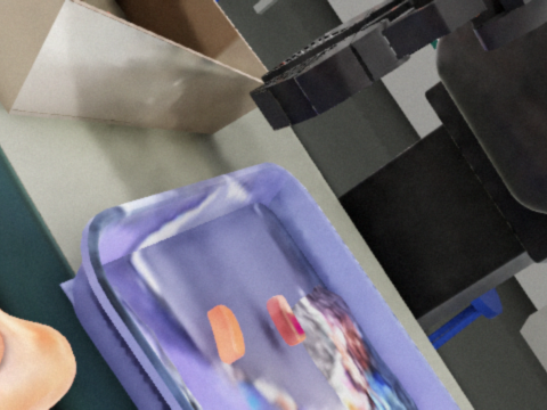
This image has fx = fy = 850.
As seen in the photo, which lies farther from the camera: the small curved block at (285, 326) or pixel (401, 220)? Pixel (401, 220).
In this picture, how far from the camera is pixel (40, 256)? Approx. 40.3 cm.
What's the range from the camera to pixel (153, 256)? Approx. 47.7 cm.
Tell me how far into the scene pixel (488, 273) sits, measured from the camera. Approx. 80.4 cm.
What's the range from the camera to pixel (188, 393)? Approx. 41.5 cm.
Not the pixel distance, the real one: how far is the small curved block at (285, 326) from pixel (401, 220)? Approx. 33.7 cm.
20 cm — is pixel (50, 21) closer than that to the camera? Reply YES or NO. NO.
